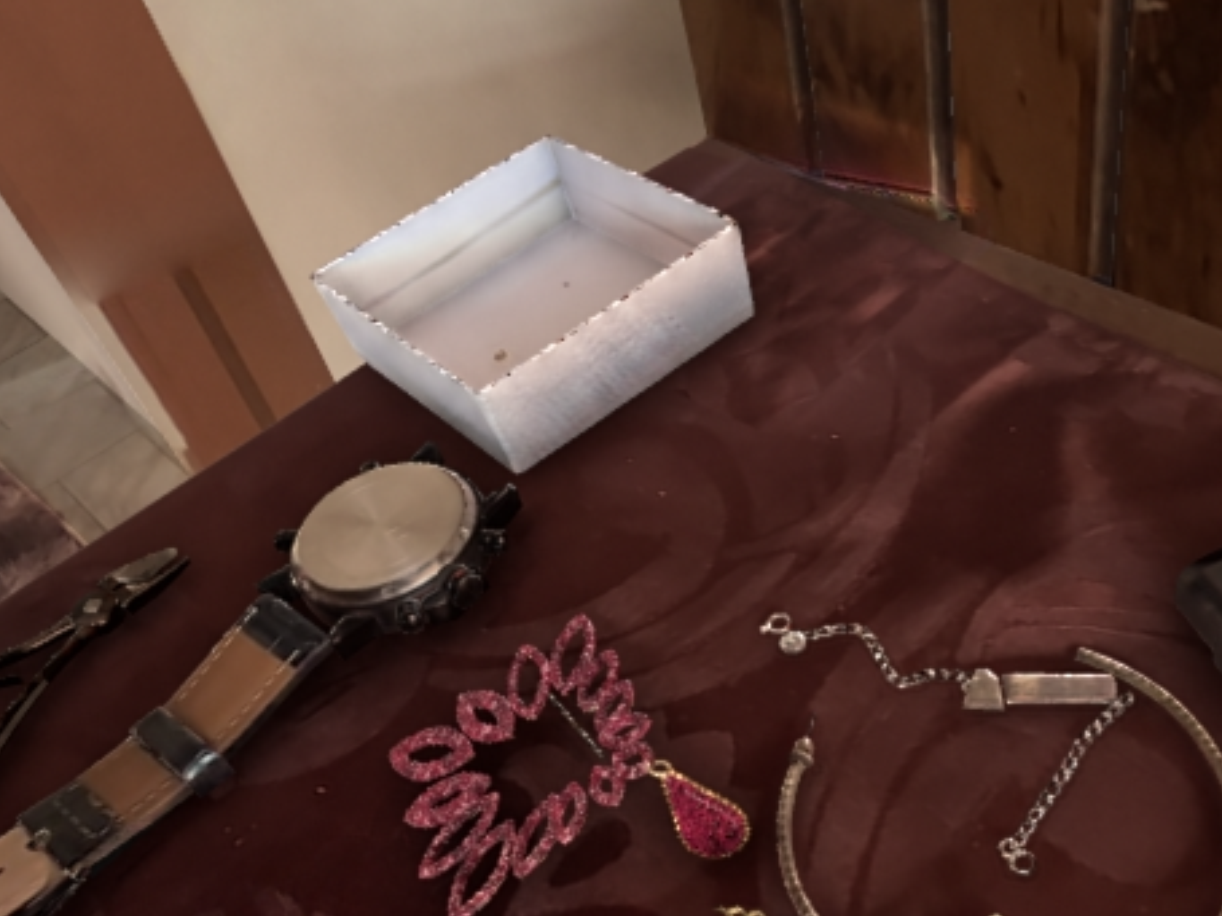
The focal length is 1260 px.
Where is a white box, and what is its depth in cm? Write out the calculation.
Position in the image: (605, 253)
Edges: (397, 385), (681, 196)
Span in the image = √((681 − 397)² + (385 − 196)²) = 341 px
Physical span ≈ 9.5 cm
Depth = focal length × physical span / span in the image = 1260 × 9.5 / 341 = 35.1 cm
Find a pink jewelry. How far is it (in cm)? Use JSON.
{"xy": [707, 828], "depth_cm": 23.9}
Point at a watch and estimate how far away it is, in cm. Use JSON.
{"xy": [444, 527], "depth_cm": 29.7}
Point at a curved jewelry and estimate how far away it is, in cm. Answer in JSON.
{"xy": [1215, 758], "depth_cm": 23.6}
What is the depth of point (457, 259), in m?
0.38
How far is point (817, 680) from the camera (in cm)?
26.8
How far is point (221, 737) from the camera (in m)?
0.28
